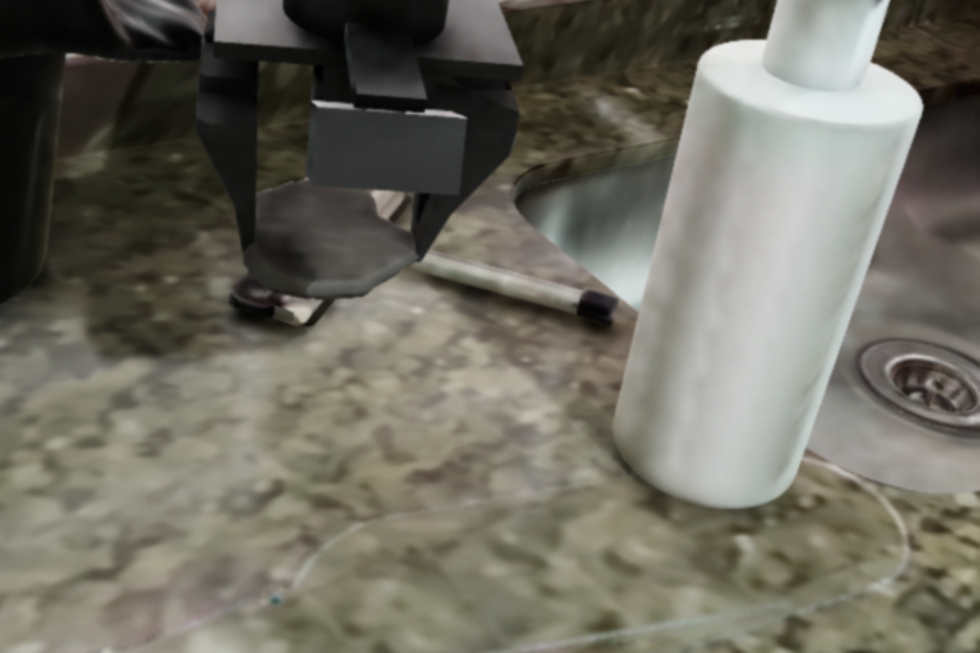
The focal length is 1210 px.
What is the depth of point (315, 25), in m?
0.40
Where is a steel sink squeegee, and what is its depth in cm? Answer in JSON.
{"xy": [467, 270], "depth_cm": 57.1}
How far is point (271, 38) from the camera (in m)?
0.39
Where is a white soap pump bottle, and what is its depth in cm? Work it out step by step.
Pixel: (772, 206)
Opposite edges: (683, 126), (893, 196)
Apparent size = √((893 - 683)² + (196 - 126)²) = 221 px
Actual size ≈ 7.1 cm
Depth = focal length · actual size / apparent size = 1210 · 7.1 / 221 = 38.9 cm
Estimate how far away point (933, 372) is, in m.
0.79
